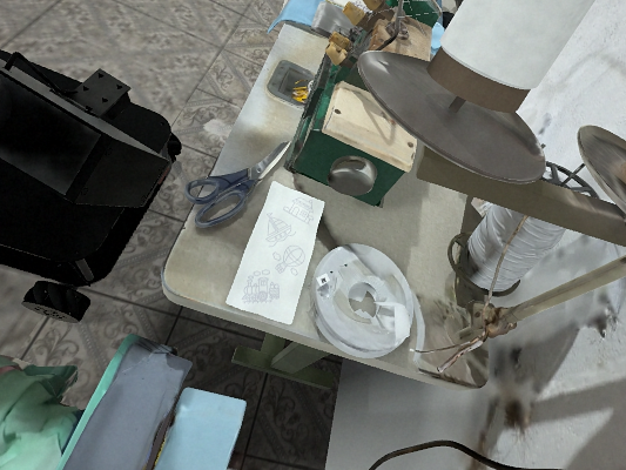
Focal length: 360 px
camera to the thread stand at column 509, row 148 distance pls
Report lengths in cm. 23.8 cm
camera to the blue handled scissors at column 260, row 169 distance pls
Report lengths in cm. 58.5 cm
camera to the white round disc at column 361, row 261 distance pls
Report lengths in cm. 55.3 cm
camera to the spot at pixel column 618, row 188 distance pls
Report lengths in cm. 24.1 cm
